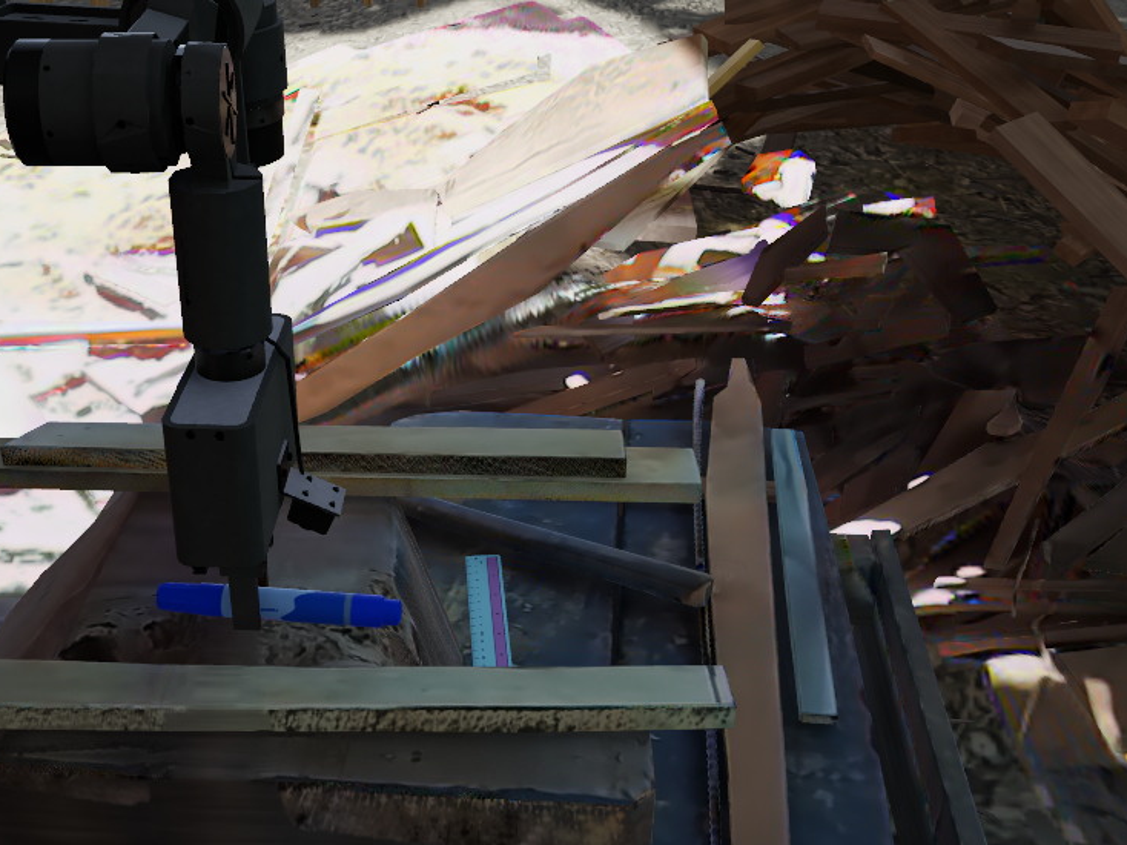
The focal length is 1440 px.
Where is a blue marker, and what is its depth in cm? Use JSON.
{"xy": [290, 598], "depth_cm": 83.0}
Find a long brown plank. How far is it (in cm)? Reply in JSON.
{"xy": [736, 587], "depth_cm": 113.1}
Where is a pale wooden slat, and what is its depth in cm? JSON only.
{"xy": [602, 450], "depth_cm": 97.0}
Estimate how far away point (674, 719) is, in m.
0.772
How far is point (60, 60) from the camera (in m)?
0.668
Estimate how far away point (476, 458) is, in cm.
96.6
